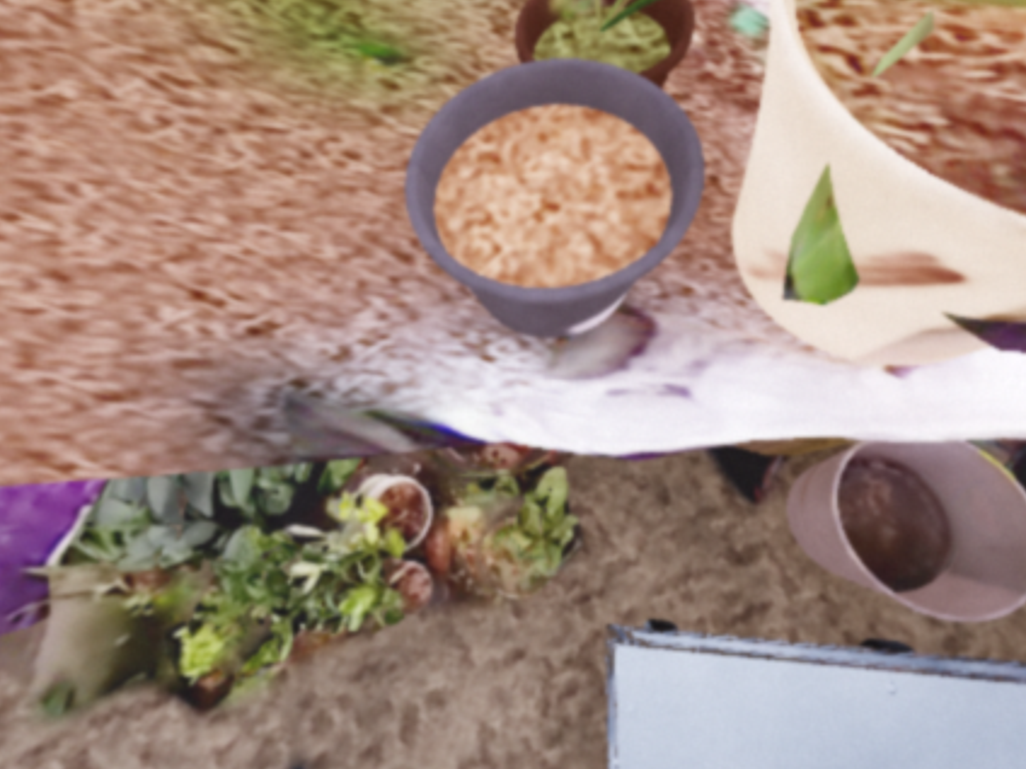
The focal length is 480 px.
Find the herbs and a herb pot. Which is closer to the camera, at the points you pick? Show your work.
Herbs: at (352, 581), depth ≈ 87.2 cm
Herb pot: at (652, 22), depth ≈ 28.9 cm
Comparison: 28.9 < 87.2
Answer: herb pot
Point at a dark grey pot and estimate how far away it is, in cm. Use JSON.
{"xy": [511, 180], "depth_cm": 23.6}
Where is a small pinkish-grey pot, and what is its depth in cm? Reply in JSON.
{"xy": [947, 538], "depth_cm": 81.9}
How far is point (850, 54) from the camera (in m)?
0.148
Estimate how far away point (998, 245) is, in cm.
12.9
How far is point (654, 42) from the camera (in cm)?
28.3
